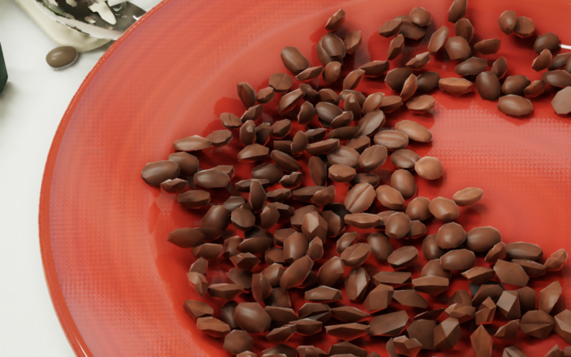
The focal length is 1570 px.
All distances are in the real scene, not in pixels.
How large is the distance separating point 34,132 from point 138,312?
4.05 inches

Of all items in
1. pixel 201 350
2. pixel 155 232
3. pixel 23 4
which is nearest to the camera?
pixel 201 350

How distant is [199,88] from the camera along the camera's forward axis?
50.3cm

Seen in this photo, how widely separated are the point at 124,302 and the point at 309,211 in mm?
67

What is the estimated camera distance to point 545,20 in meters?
0.528

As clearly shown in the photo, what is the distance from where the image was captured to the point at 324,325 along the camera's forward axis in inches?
17.74

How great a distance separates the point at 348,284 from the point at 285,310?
0.073 feet

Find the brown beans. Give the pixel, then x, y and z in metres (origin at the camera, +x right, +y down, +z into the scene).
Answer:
(372,163), at (0.027, -0.005, 0.480)

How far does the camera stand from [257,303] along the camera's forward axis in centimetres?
44.4

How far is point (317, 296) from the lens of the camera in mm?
447

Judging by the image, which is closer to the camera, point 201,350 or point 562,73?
point 201,350

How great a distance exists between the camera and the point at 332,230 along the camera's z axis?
470 millimetres

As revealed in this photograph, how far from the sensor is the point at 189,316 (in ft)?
1.449

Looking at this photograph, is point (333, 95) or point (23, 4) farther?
point (23, 4)

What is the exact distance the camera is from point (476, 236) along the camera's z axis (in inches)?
18.18

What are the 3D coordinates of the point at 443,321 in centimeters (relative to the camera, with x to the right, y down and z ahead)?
(4.5, 4.1, 44.9)

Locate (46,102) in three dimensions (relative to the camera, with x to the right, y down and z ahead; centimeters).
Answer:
(-8.0, -2.5, 52.4)
